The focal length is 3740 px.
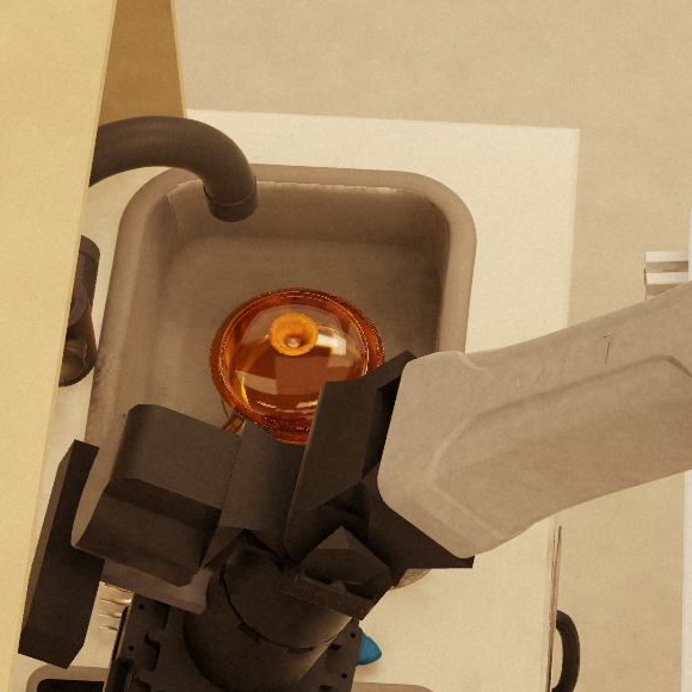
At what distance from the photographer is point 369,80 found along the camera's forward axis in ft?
9.178

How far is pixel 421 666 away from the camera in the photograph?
1749 mm

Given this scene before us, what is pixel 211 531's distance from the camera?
57.54 inches

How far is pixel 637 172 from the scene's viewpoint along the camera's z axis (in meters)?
2.743

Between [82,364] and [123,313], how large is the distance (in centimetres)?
5.4

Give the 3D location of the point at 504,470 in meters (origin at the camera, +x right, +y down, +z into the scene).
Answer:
(0.058, 0.046, 1.375)

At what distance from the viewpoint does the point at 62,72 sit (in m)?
1.404

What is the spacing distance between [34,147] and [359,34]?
1452mm

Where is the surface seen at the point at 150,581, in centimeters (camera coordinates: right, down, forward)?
(-8.0, 9.7, 153.7)

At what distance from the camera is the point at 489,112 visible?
109.35 inches

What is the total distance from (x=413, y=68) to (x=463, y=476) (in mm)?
1445

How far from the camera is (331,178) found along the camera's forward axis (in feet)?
6.237

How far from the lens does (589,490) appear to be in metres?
1.377

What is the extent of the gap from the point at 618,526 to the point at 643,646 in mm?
95

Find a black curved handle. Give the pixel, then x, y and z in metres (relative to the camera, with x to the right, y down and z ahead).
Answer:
[564, 684], at (0.111, 0.171, 1.888)

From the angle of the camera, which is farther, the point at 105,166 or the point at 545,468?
the point at 105,166

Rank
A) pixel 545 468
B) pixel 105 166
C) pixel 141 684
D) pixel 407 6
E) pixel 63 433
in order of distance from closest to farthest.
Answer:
pixel 545 468, pixel 141 684, pixel 105 166, pixel 63 433, pixel 407 6
